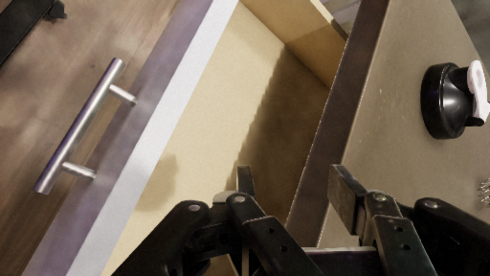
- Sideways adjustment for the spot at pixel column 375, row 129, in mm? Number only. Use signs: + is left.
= -110
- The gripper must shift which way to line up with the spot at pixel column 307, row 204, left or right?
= right
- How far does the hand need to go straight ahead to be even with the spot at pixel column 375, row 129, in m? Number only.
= 0.119
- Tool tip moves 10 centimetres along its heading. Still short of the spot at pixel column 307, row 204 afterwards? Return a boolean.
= False
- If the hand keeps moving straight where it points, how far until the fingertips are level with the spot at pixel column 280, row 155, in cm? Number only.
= 26.0
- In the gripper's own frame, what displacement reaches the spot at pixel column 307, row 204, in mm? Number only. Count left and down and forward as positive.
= [-34, 62, 76]
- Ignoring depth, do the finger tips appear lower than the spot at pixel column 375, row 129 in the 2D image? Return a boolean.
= True
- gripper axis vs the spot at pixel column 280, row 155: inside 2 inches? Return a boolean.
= False
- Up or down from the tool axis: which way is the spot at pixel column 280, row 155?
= down
